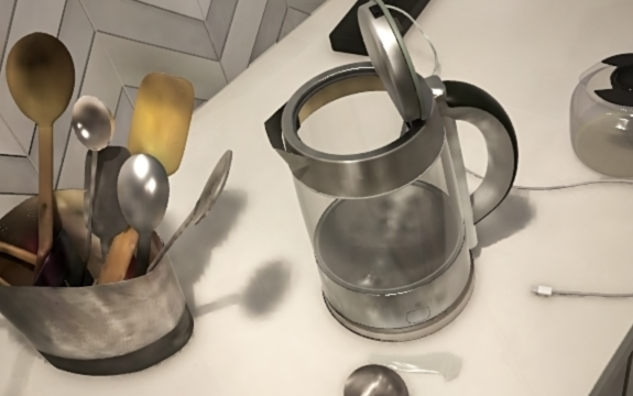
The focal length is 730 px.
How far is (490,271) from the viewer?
747mm

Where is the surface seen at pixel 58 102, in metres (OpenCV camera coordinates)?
(-0.242, -0.089, 0.687)

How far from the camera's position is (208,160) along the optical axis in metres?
0.960

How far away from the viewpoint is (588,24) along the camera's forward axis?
0.990 m

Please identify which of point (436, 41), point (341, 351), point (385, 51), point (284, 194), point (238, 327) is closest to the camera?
point (385, 51)

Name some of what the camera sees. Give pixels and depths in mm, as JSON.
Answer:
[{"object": "brown wooden spoon", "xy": [52, 85], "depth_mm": 674}, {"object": "steel spoon", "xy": [141, 199], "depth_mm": 680}, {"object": "yellow wooden turner", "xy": [154, 135], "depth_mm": 683}, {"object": "glass kettle", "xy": [396, 218], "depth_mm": 599}]

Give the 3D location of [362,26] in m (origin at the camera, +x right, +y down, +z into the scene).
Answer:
(0.037, -0.137, 0.587)

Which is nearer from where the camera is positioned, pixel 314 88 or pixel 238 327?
pixel 314 88

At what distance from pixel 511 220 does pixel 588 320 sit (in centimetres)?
14.2

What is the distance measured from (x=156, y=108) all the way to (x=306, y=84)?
14.5 cm

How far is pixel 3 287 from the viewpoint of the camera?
647mm

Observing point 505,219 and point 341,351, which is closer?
point 341,351

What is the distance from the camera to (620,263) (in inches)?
28.40

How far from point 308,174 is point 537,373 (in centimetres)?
27.9

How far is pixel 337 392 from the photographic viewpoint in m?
0.688

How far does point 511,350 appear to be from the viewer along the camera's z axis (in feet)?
2.235

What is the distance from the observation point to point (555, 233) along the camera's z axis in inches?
30.01

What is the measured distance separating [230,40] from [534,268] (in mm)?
543
